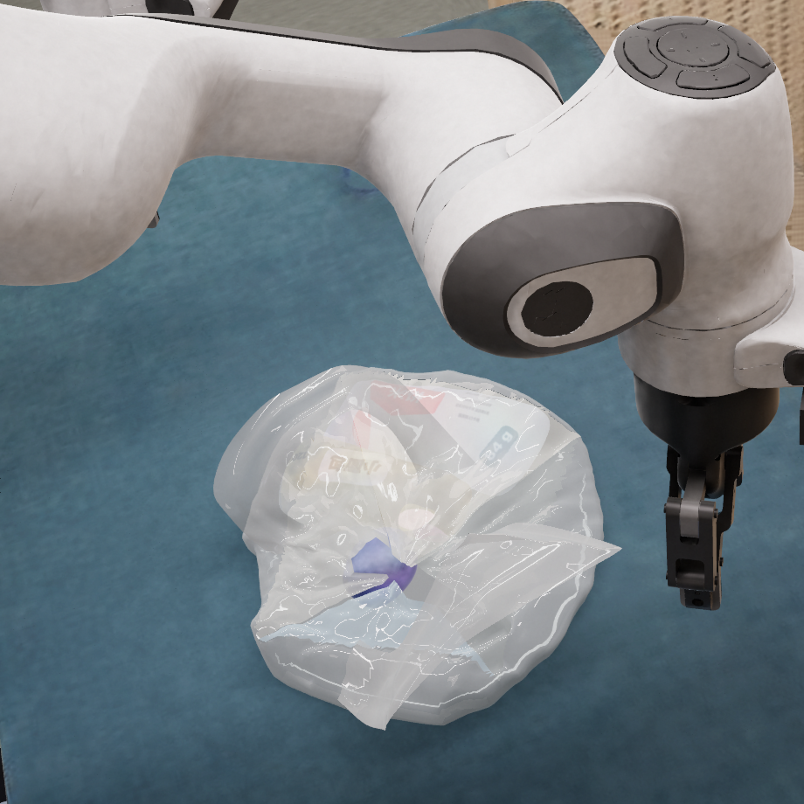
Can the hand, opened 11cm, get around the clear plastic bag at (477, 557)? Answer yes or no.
No.
